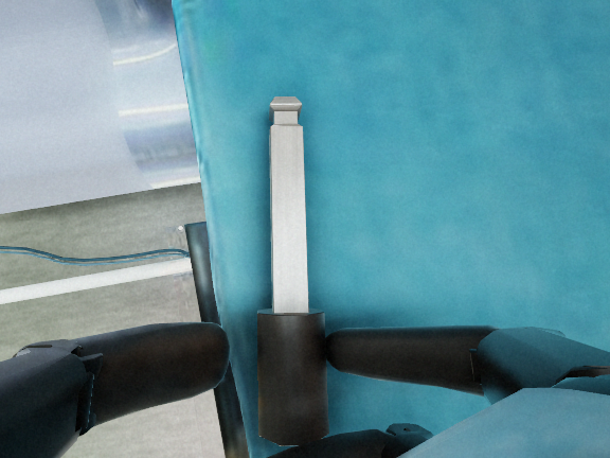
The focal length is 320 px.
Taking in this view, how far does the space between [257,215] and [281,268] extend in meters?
0.023

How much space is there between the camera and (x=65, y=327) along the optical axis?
2.332ft

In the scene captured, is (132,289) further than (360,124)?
Yes

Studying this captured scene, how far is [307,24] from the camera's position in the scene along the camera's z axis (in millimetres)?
112

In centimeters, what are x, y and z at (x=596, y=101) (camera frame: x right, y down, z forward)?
(10.0, -4.4, 12.4)

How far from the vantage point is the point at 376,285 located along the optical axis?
108 mm

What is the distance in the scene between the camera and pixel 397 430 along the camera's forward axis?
0.072 meters

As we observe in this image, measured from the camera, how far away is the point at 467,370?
0.224 feet

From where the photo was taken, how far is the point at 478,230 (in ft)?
0.376

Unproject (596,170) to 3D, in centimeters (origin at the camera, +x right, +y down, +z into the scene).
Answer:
(9.8, -2.0, 12.2)

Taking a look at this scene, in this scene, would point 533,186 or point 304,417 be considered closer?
point 304,417

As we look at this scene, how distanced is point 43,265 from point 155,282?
0.278 meters

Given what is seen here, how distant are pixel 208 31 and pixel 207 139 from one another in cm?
3.8

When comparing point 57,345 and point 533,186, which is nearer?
point 57,345

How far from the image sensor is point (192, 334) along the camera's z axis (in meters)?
0.077

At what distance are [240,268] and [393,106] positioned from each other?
76mm

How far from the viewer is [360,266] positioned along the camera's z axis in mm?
108

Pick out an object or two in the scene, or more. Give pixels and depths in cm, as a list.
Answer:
- grey rod (303, 333): 8.4 cm
